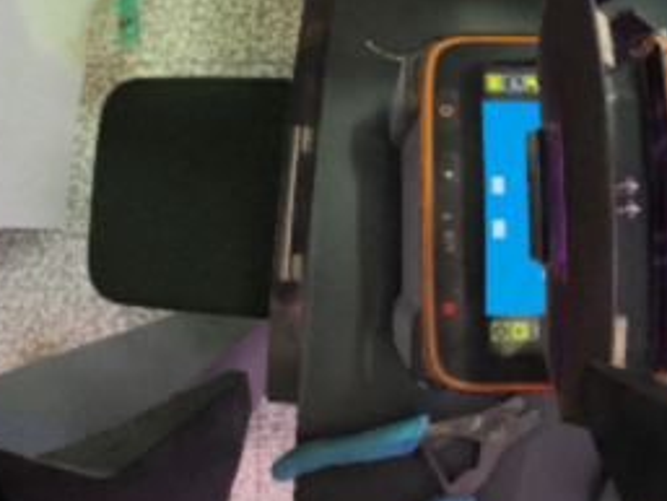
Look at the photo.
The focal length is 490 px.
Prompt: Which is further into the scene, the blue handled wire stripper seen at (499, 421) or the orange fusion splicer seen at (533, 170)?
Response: The blue handled wire stripper

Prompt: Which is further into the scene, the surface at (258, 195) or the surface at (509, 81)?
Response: The surface at (258, 195)

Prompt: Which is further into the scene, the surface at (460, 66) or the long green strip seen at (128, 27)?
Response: The long green strip seen at (128, 27)

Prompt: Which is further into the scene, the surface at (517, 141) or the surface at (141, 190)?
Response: The surface at (141, 190)

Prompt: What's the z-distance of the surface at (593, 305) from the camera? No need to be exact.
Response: 11 centimetres

